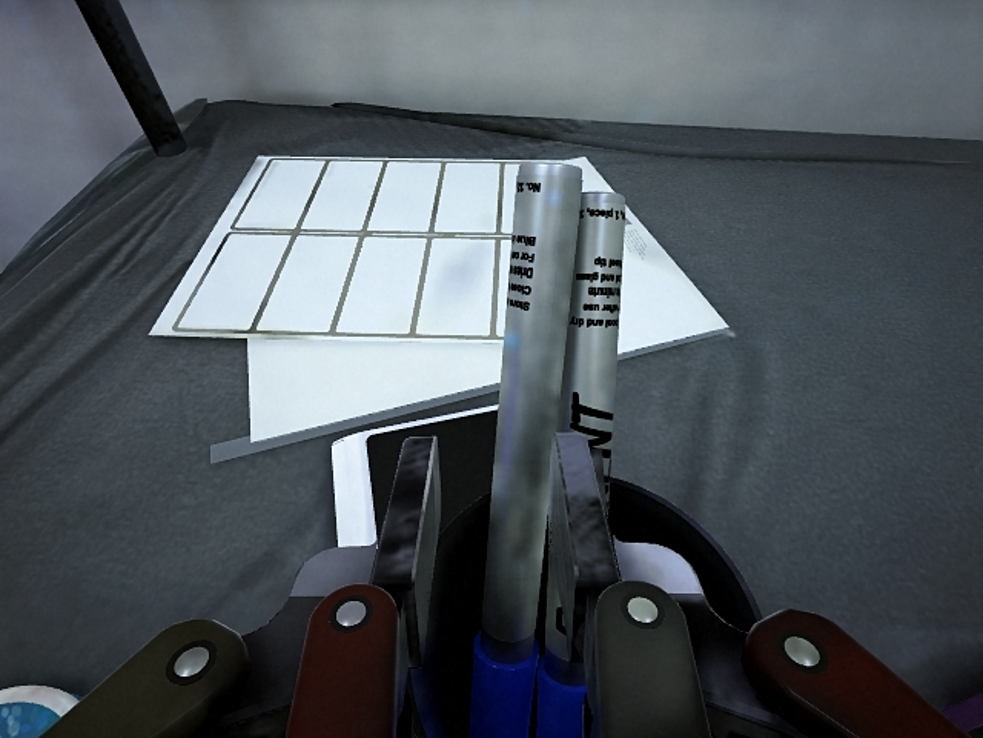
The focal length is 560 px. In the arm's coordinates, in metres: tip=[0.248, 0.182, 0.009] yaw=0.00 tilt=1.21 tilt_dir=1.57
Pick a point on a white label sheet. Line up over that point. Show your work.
White label sheet: pixel (344, 277)
Where the gripper would land: (494, 523)
Error right in the picture ≈ -0.103 m
Error up in the picture ≈ 0.236 m
Picture right, in the arm's axes = (cos(yaw), sin(yaw)) = (cos(0.00), sin(0.00)) = (1.000, 0.000)
Picture up, in the arm's axes = (-sin(yaw), cos(yaw)) = (0.000, 1.000)
Move = error right × picture right + error up × picture up = -0.103 × (1.000, 0.000) + 0.236 × (0.000, 1.000) = (-0.103, 0.236) m
Goal = tip + move = (0.248, 0.182) + (-0.103, 0.236) = (0.145, 0.418) m
Distance to move = √((-0.103)² + 0.236²) = 0.257 m
Already lined up (within 0.02 m)? 0.257 ≥ 0.02, so no
